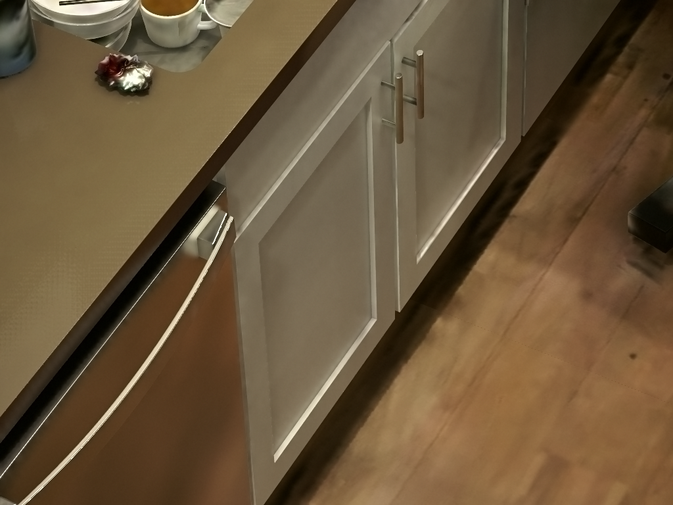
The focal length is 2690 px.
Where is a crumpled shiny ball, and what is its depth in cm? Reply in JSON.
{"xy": [125, 71], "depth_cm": 333.9}
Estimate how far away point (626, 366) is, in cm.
422.9
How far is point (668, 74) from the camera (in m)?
4.660
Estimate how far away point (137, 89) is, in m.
3.332
